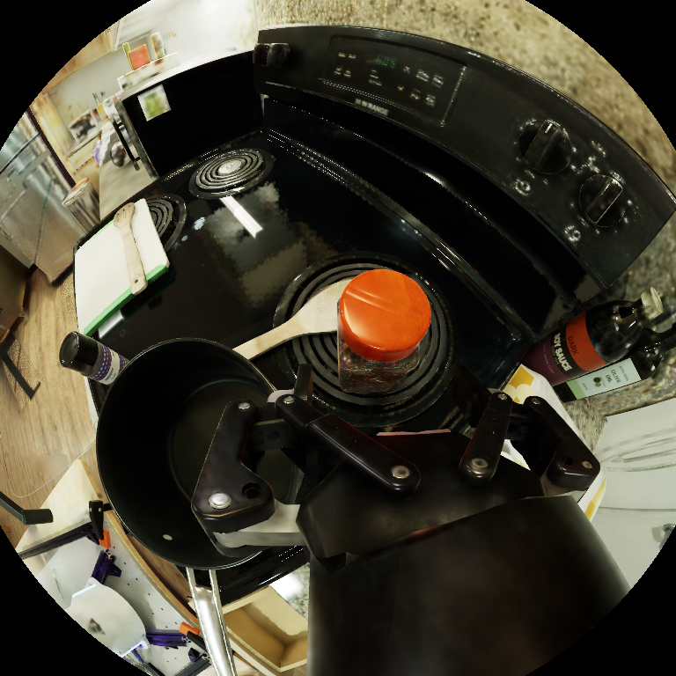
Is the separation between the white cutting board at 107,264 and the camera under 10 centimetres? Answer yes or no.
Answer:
no
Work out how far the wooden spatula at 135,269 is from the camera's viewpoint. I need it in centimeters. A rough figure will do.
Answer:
32 centimetres
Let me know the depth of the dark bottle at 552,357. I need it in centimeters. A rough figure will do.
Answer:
28 centimetres
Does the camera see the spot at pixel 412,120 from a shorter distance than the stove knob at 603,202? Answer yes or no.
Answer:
no
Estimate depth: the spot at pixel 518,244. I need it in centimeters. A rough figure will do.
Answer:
27 centimetres
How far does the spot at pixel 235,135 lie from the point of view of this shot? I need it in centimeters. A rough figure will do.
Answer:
54 centimetres
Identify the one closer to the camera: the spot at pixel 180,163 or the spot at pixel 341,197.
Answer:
the spot at pixel 341,197
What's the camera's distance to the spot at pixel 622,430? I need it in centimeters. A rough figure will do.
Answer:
32 centimetres
